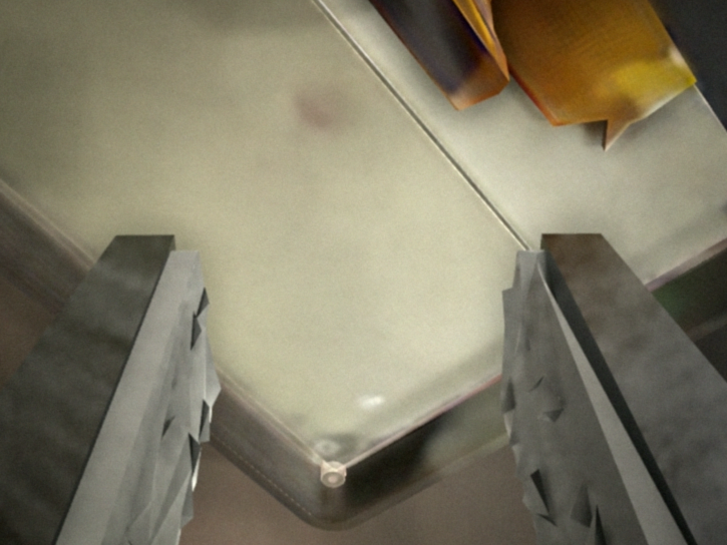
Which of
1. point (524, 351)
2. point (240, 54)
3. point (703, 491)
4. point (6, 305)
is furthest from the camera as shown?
point (6, 305)

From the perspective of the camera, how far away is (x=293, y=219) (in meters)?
0.106

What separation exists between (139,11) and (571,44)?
42 millimetres

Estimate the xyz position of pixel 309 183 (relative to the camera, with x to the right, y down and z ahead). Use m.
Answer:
(-0.006, -0.010, 0.103)

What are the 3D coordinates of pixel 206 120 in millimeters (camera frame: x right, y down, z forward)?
(-16, -16, 99)

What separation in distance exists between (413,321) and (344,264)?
0.011m

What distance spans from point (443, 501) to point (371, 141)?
2.36 inches

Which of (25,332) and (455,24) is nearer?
(455,24)

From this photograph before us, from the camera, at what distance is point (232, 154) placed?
3.99 inches

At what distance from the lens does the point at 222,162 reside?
10.2cm

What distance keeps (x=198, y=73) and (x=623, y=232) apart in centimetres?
4.9

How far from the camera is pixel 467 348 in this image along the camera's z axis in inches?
4.56

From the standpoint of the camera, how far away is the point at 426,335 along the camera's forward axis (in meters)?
0.115

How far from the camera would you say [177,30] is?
9.4 centimetres

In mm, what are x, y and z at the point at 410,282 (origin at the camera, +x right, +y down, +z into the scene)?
(5, 1, 110)

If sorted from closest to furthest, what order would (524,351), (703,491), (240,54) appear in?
1. (703,491)
2. (524,351)
3. (240,54)

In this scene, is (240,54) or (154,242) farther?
(240,54)

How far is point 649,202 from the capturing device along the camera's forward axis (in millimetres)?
105

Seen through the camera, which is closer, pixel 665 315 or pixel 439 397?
pixel 665 315

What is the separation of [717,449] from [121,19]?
0.070 m

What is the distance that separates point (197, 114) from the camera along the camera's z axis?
9.9 cm

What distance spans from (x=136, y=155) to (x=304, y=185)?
0.059ft

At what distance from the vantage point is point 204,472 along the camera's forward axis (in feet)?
0.438
